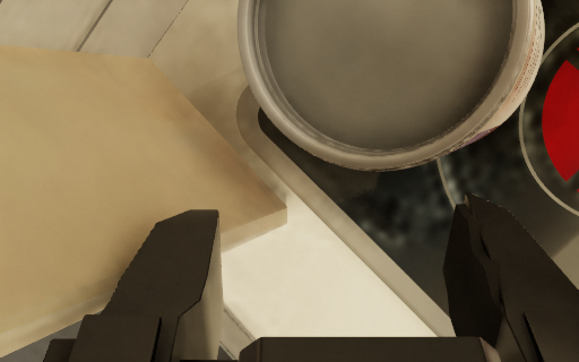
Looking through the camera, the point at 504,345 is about 10.7 cm away.
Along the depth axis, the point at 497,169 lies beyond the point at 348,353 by 11.8 cm.
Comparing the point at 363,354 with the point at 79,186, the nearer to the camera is the point at 363,354.
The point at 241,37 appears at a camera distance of 15.2 cm.
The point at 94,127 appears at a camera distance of 17.4 cm.
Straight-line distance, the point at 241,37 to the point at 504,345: 8.7 cm.
